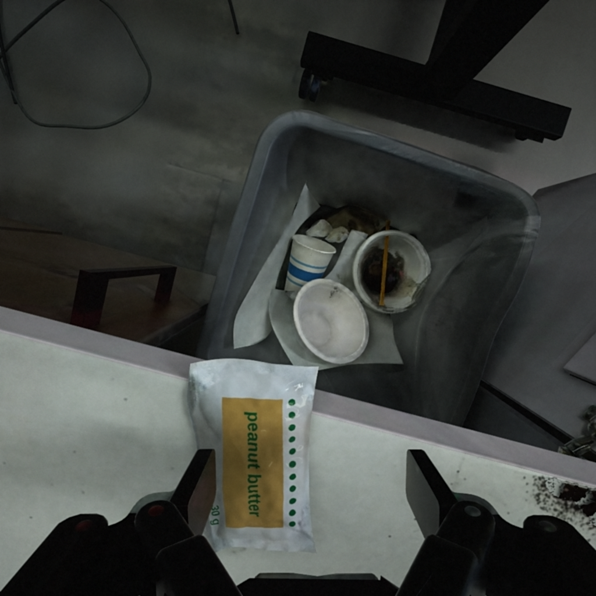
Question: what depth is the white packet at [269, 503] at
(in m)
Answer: 0.205

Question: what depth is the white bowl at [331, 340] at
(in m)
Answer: 0.715

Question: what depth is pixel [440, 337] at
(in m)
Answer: 0.582

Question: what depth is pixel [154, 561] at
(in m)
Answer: 0.094

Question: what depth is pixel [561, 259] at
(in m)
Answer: 0.645

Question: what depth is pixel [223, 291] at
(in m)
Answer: 0.517

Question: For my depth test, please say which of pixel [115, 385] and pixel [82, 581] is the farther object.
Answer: pixel [115, 385]

